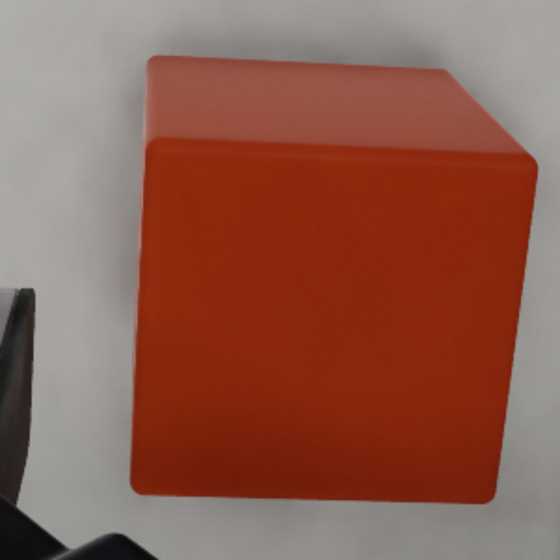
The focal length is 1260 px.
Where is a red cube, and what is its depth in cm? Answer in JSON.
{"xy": [400, 276], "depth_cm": 16.0}
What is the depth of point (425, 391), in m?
0.165
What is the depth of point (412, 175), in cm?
15.7
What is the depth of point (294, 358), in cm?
16.3
